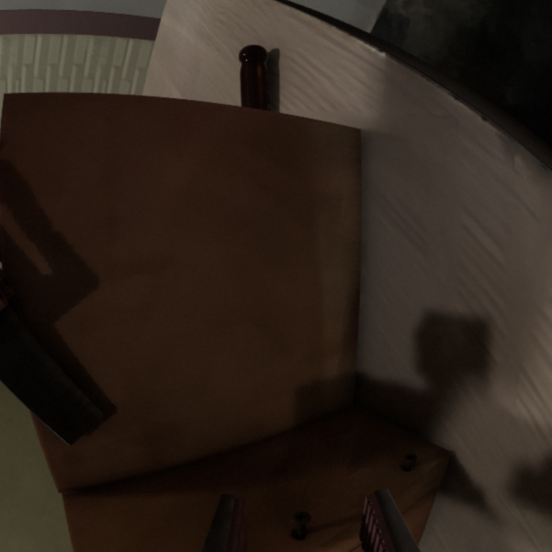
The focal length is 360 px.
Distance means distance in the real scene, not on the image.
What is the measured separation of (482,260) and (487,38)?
4.609 feet

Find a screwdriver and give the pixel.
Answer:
[252,73]

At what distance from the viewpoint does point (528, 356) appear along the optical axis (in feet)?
0.411

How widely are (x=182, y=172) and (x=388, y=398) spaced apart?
0.163 m

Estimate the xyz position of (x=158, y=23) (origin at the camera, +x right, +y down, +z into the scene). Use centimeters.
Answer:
(-43.2, -91.4, 104.8)

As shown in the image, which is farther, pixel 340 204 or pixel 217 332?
pixel 340 204

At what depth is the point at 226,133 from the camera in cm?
14.8

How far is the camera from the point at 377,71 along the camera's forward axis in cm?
17.4

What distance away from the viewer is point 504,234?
0.131 meters

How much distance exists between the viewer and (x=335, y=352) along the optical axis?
8.00 inches

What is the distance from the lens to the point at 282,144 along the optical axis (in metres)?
0.164

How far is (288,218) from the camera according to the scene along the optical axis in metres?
0.172

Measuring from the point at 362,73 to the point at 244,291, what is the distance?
0.459 feet

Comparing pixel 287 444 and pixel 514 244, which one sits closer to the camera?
pixel 514 244

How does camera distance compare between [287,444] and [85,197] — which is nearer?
[85,197]

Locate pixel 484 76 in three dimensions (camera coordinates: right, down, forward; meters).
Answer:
(0.771, -0.733, 1.044)

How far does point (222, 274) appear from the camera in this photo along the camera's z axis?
0.157 meters

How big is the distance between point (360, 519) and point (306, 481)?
0.034 m
